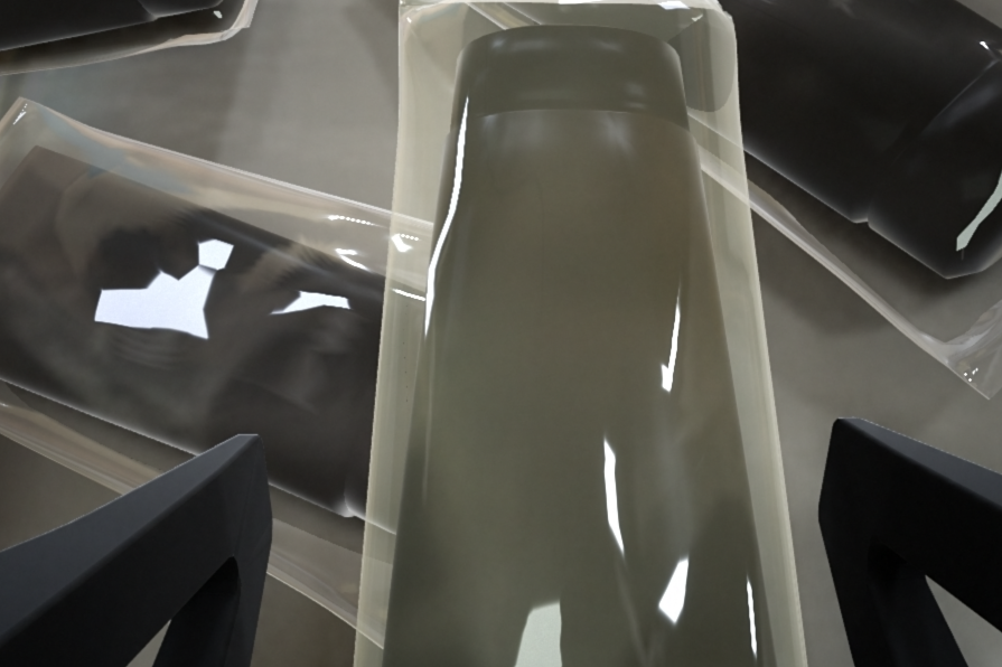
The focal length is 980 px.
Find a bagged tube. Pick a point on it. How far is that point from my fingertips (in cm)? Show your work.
Where the fingertips would meet: pixel (544, 476), depth ~ 11.4 cm
Bagged tube: pixel (595, 273), depth ~ 12.5 cm
Forward = object depth - fingertip depth = 12.5 - 11.4 = 1.1 cm
Right of the fingertips ~ 0.7 cm
Down from the fingertips ~ -2.4 cm
Straight-line distance = sqrt(forward**2 + right**2 + down**2) = sqrt(1.1**2 + 0.7**2 + (-2.4)**2) = 2.7 cm
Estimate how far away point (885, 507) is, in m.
0.095
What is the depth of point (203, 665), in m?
0.097
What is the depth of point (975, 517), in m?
0.079
